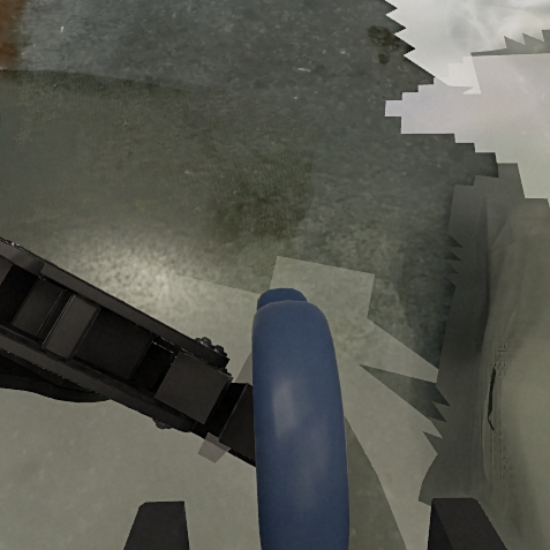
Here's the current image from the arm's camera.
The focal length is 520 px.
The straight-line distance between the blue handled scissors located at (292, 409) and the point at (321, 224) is 28.8 cm.
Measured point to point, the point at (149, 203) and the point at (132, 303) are 7.3 cm apart.
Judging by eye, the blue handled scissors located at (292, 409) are 7.0 cm from the camera.
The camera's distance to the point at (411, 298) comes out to 33.4 cm.
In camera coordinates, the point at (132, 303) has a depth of 32.5 cm.
